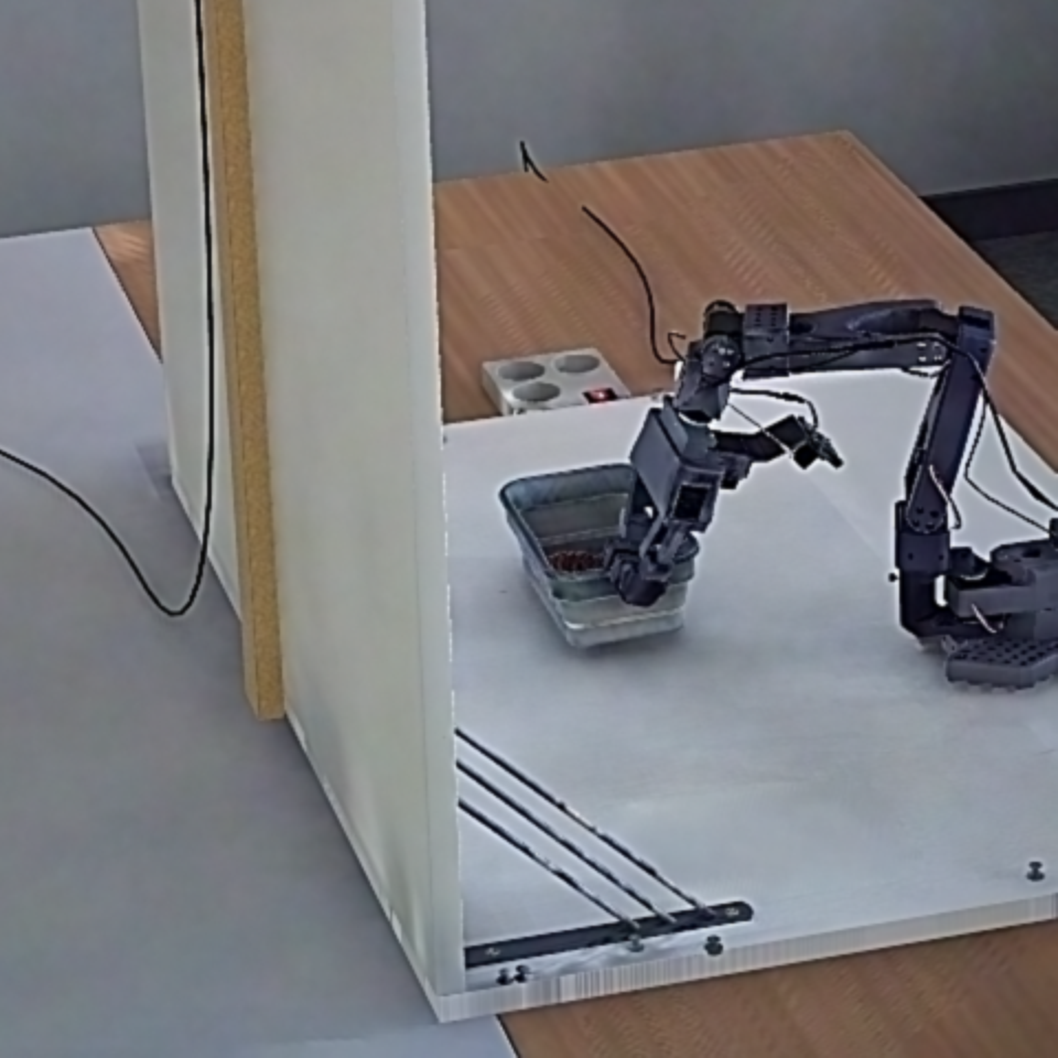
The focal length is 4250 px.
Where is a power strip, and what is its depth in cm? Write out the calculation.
Pixel: (514, 391)
Edges: (487, 390), (614, 372)
Apparent span = √((614 - 487)² + (390 - 372)²) = 128 px
Actual span ≈ 10.1 cm
Depth = focal length · actual span / apparent span = 4250 · 10.1 / 128 = 335.4 cm
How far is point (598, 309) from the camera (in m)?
3.509
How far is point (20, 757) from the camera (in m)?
2.839
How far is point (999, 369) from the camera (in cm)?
335.8
